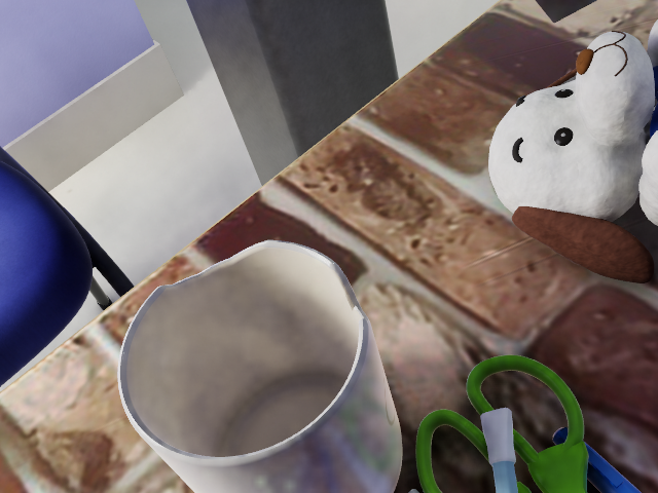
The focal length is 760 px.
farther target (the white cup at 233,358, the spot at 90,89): the spot at 90,89
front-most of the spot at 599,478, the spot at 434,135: the spot at 599,478
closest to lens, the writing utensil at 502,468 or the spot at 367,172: the writing utensil at 502,468
